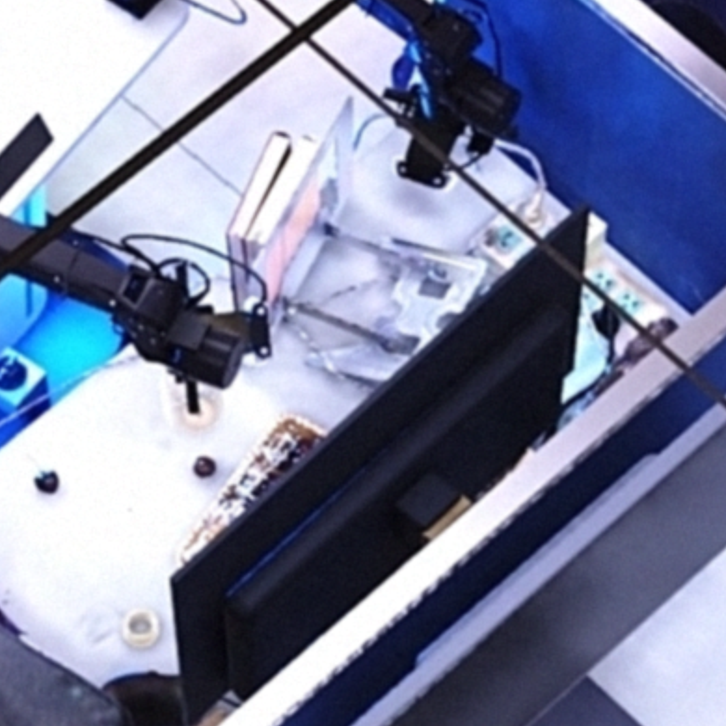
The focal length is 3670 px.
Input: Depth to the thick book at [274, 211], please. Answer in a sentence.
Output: The camera is separated from the thick book at [274, 211] by 416cm.
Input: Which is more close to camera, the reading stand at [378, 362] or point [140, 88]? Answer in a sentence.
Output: The reading stand at [378, 362] and point [140, 88] differ in depth, and the closer of them is the reading stand at [378, 362].
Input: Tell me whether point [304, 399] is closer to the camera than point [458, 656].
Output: No
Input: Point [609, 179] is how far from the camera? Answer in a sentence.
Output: Relative to the camera, point [609, 179] sits at a depth of 430cm.
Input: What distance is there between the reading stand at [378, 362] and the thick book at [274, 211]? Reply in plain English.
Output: Straight-line distance, the reading stand at [378, 362] to the thick book at [274, 211]: 25cm.
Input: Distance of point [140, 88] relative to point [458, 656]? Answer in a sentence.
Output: Point [140, 88] lies at a distance from point [458, 656] of about 204cm.
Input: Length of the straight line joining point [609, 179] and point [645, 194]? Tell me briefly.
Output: Straight-line distance, point [609, 179] to point [645, 194]: 6cm.
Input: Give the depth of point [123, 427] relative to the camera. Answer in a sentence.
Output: The distance between the lens and point [123, 427] is 430cm.
